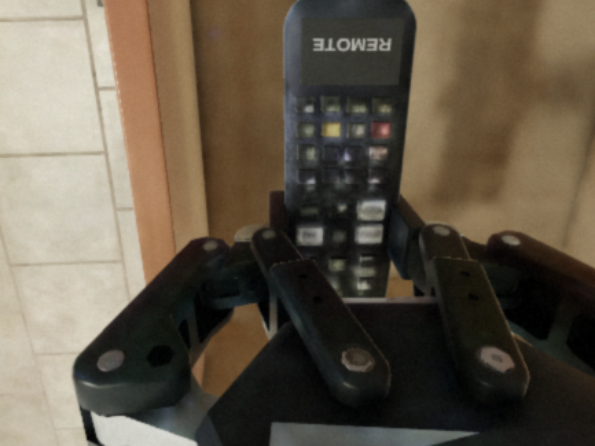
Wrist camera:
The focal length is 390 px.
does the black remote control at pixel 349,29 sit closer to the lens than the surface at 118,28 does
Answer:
yes
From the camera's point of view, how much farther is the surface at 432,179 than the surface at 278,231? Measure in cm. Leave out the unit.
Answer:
24.3
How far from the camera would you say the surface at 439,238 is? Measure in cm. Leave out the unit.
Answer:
12.9
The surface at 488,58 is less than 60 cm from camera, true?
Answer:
yes
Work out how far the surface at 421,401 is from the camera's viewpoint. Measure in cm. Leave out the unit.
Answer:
7.8
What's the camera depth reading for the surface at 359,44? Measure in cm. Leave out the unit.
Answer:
12.9
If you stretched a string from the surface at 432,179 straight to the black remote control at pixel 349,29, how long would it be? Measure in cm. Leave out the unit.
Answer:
26.6
